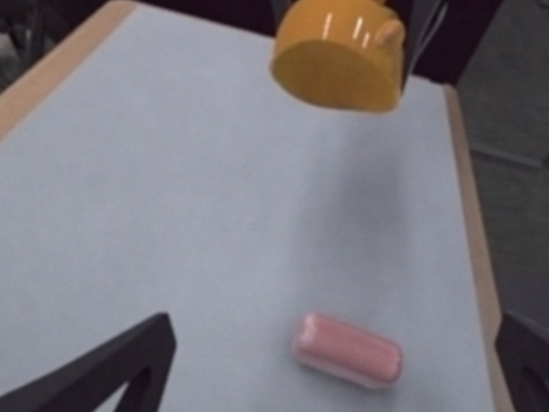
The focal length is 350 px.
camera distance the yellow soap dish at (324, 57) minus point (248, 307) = -6.5 cm.
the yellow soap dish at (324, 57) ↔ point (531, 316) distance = 80.1 cm.
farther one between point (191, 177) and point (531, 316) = Point (531, 316).
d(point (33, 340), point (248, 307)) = 15.5 cm.
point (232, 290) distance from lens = 31.3 cm.
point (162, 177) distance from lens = 38.7 cm.
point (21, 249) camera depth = 32.7 cm.
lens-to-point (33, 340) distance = 28.2 cm.
